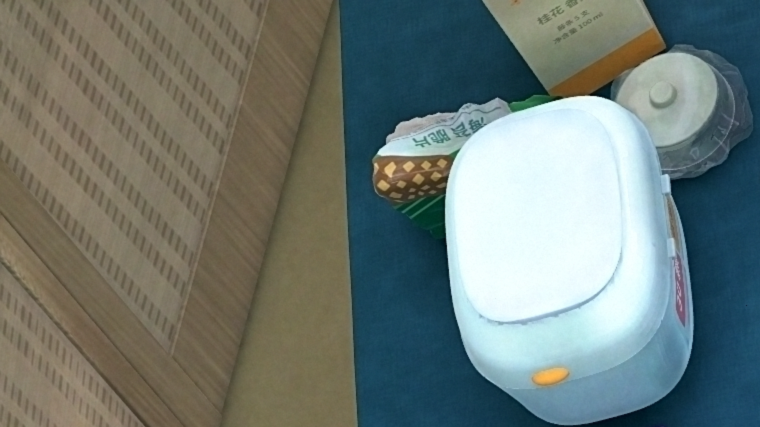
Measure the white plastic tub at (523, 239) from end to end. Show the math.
Actual span ≈ 17.1 cm
Edge pixels: (528, 108), (605, 418)
Span in the image = √((605 − 528)² + (418 − 108)²) = 319 px
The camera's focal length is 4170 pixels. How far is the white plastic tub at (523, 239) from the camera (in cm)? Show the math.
Depth = focal length × actual span ÷ span in the image = 4170 × 17.1 ÷ 319 = 223.5 cm
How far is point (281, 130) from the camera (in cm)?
337.7
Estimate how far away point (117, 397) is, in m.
3.150
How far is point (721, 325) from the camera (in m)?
2.270
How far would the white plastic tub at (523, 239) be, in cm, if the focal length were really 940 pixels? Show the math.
Depth = focal length × actual span ÷ span in the image = 940 × 17.1 ÷ 319 = 50.4 cm
